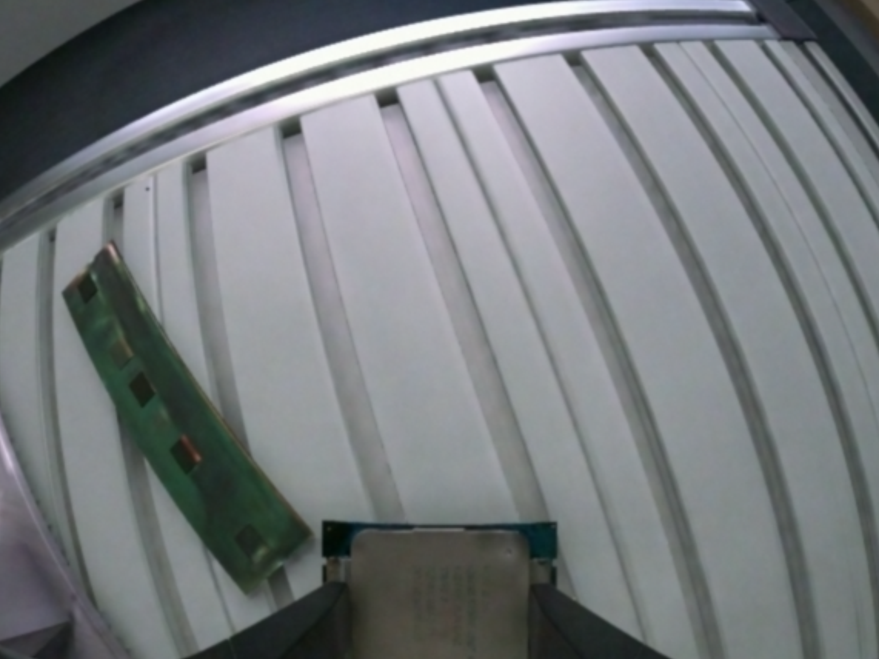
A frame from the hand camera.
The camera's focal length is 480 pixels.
In my own camera frame, to point at the memory module I have to go up.
I need to move sideways to line up with the memory module, and the move is 4 inches to the left.
